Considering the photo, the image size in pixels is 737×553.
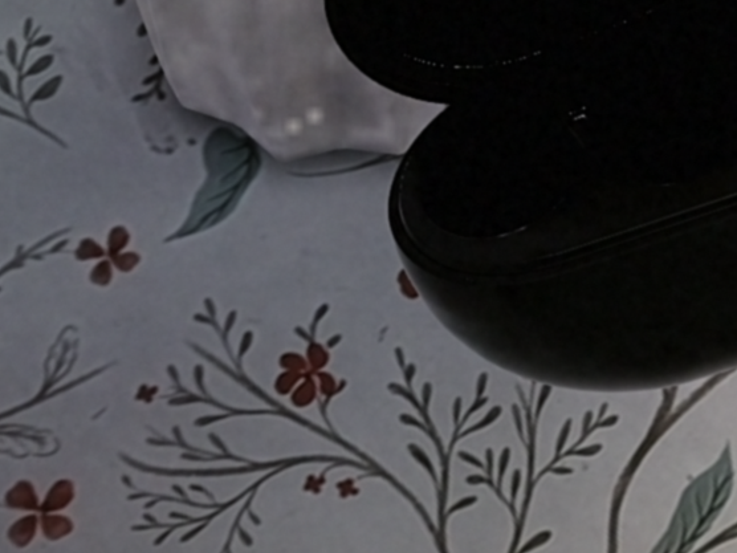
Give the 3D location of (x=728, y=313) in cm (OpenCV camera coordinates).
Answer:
(2.8, 0.3, 10.6)

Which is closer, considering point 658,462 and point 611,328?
point 611,328

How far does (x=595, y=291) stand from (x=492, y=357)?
1.3 cm

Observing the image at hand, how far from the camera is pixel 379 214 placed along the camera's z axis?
11.75 inches

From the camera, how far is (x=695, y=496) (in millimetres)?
273

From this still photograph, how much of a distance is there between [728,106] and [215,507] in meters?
0.183

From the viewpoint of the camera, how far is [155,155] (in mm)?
305

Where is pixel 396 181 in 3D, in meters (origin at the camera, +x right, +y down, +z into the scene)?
(0.002, -0.008, 0.115)

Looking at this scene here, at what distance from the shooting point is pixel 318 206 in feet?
0.983

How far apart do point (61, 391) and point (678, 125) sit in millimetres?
195

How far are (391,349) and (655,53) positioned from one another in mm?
179

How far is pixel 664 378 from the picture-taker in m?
0.113

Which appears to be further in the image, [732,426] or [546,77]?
[732,426]

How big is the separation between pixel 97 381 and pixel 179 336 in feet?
0.061

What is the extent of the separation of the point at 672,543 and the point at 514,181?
169 mm

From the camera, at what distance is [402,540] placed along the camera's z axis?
273mm

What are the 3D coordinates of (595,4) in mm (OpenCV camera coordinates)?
(19, -23, 118)

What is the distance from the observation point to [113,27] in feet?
1.041

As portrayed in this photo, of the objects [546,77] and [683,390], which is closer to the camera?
[546,77]

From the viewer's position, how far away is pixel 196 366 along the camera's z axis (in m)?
0.288

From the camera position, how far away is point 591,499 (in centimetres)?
27.4
